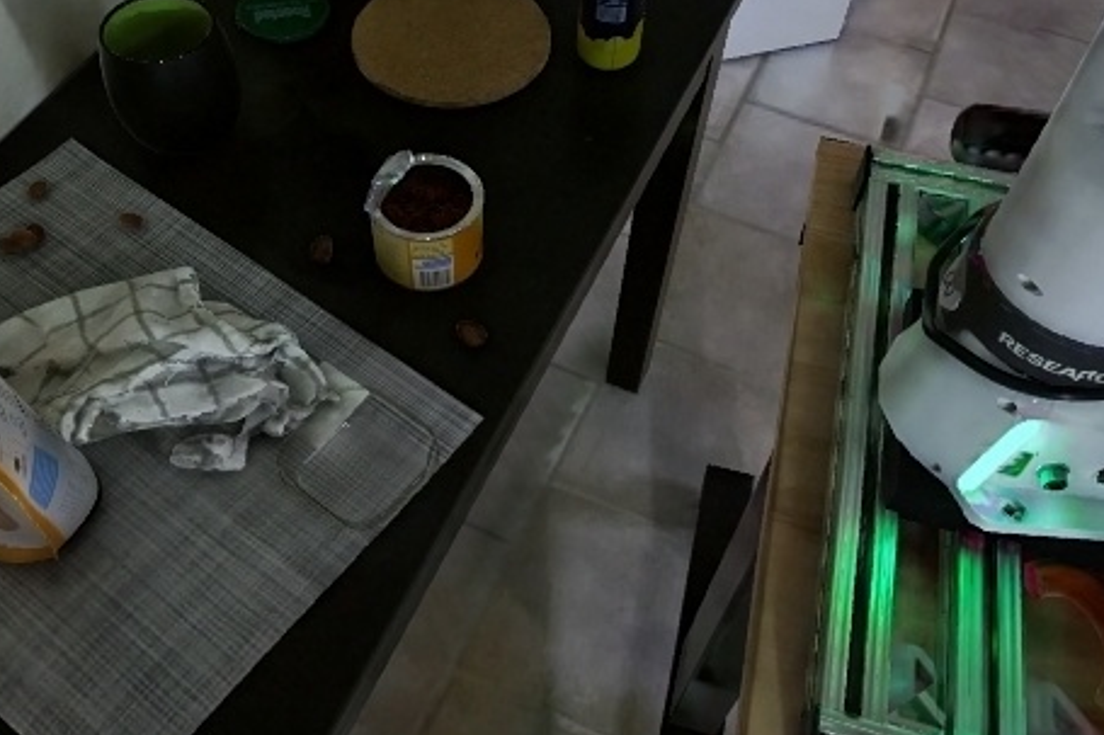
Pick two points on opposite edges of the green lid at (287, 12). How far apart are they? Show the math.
Physical size ≈ 8.9 cm
Edge pixels: (235, 12), (329, 12)
Size in pixels = 329 − 235 = 94 px
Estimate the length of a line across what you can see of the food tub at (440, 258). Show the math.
Physical size ≈ 10.4 cm
Edge pixels: (423, 153), (423, 290)
Size in pixels = 290 − 153 = 137 px
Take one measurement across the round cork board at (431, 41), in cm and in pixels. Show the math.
Physical size ≈ 18.1 cm
Edge pixels: (351, 41), (550, 41)
Size in pixels = 550 − 351 = 199 px
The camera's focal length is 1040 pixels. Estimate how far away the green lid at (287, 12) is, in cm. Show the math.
Distance from the camera = focal length × physical size ÷ size in pixels = 1040 × 8.9 ÷ 94 = 98.5 cm
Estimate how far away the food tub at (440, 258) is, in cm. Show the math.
Distance from the camera = focal length × physical size ÷ size in pixels = 1040 × 10.4 ÷ 137 = 78.9 cm
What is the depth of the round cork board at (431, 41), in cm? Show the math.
Distance from the camera = focal length × physical size ÷ size in pixels = 1040 × 18.1 ÷ 199 = 94.6 cm
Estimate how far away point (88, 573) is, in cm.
64.8
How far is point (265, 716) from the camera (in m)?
0.60
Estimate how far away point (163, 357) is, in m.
0.66
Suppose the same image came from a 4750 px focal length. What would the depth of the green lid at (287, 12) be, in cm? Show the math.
Distance from the camera = focal length × physical size ÷ size in pixels = 4750 × 8.9 ÷ 94 = 449.7 cm
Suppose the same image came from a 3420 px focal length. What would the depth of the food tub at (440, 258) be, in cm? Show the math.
Distance from the camera = focal length × physical size ÷ size in pixels = 3420 × 10.4 ÷ 137 = 259.6 cm
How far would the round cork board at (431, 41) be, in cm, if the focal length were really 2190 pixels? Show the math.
Distance from the camera = focal length × physical size ÷ size in pixels = 2190 × 18.1 ÷ 199 = 199.2 cm
